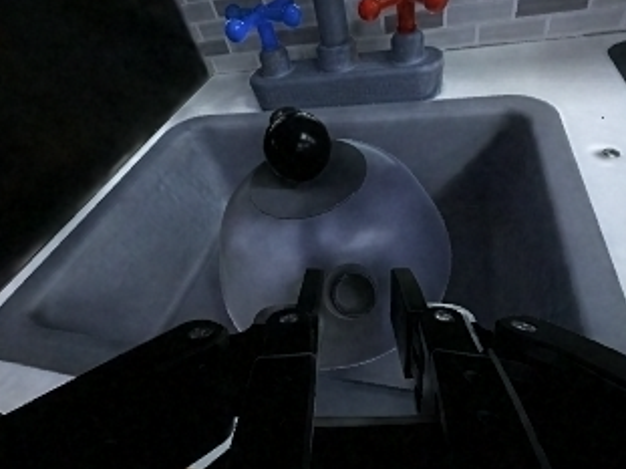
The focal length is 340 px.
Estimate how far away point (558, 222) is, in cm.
13.2
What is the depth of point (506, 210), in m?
0.198
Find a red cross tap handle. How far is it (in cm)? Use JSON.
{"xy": [381, 1], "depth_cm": 18.1}
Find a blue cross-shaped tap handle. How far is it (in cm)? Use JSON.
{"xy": [254, 15], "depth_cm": 20.7}
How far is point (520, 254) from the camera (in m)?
0.165
